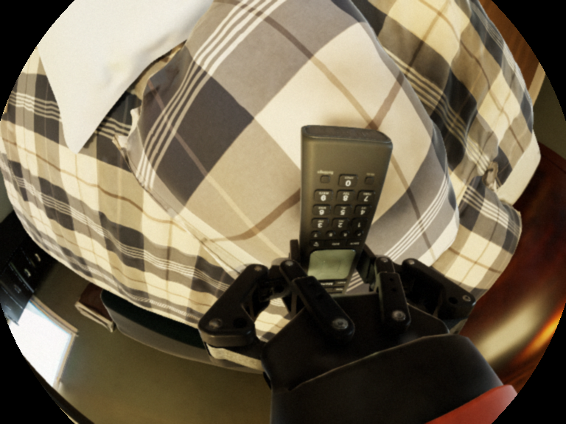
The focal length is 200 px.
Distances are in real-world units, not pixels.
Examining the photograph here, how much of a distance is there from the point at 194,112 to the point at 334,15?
0.164 m

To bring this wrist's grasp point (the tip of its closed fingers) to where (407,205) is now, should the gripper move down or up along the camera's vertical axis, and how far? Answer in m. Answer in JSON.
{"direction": "up", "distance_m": 0.037}

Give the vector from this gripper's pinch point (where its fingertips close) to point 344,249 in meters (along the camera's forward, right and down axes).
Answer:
(-0.034, 0.006, -0.005)

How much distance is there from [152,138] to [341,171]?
0.721 ft

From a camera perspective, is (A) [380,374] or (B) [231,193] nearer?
(A) [380,374]

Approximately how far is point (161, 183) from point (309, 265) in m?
0.213

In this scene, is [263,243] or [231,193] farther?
[263,243]

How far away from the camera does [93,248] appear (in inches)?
18.55

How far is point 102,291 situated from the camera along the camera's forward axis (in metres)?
0.980

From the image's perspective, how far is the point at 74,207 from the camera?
1.239 ft

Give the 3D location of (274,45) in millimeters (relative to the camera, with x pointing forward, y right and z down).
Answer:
(130, -7, -138)

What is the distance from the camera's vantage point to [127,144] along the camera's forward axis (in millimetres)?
241

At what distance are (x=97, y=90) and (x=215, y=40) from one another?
243 mm

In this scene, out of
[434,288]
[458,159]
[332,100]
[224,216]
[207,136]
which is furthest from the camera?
[458,159]

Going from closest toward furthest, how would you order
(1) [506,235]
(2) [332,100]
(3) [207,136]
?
(2) [332,100]
(3) [207,136]
(1) [506,235]

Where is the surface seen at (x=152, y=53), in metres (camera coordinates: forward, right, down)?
(0.194, -0.193, -0.235)

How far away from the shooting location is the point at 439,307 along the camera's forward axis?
75 millimetres

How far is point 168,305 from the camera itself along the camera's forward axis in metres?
0.625

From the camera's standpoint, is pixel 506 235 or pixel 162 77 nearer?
pixel 162 77

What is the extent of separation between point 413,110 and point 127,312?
1.665m

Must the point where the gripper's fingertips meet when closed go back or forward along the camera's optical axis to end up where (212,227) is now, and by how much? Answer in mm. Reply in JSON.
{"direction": "forward", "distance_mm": 86}

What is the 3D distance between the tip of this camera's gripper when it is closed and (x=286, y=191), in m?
0.061

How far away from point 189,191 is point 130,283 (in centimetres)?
58.9

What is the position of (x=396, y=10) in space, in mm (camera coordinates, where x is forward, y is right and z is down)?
(177, 184, -326)

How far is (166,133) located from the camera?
18.7 cm

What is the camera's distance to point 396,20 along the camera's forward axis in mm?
190

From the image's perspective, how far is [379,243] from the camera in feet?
0.710
